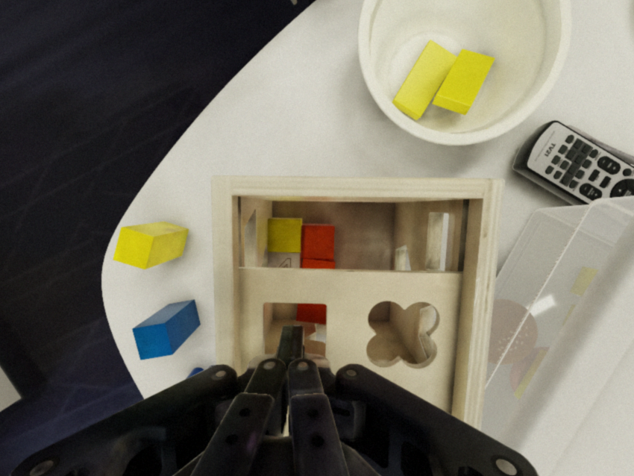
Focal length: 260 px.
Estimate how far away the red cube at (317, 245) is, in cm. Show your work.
Real span ≈ 3.0 cm
Endpoints: (317, 258), (318, 223)
Apparent span = √((318 − 317)² + (258 − 223)²) = 35 px
Depth = focal length × real span / apparent span = 260 × 3.0 / 35 = 22.3 cm
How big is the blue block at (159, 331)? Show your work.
Real span ≈ 6.4 cm
Endpoints: (134, 338), (199, 322)
Apparent span = √((199 − 134)² + (338 − 322)²) = 67 px
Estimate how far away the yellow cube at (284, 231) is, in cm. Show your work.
Real span ≈ 3.0 cm
Endpoints: (284, 252), (285, 218)
Apparent span = √((285 − 284)² + (252 − 218)²) = 34 px
Depth = focal length × real span / apparent span = 260 × 3.0 / 34 = 22.9 cm
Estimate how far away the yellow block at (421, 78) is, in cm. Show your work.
Real span ≈ 3.0 cm
Endpoints: (410, 71), (437, 88)
Apparent span = √((437 − 410)² + (88 − 71)²) = 32 px
Depth = focal length × real span / apparent span = 260 × 3.0 / 32 = 24.4 cm
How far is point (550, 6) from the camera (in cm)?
19.3
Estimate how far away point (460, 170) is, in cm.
26.0
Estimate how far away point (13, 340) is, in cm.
107.2
